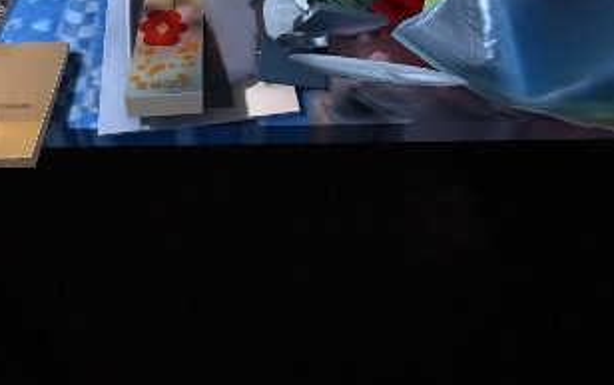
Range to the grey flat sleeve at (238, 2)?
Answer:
Roughly 738 mm.
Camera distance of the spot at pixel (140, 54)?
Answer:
Roughly 663 mm.
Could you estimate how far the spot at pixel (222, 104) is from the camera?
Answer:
Roughly 664 mm.
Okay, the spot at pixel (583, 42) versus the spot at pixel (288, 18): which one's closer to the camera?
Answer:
The spot at pixel (583, 42).
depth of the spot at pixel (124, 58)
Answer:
Roughly 704 mm.
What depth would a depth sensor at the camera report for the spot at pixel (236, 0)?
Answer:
Roughly 739 mm.
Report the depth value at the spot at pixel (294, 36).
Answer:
Roughly 668 mm.
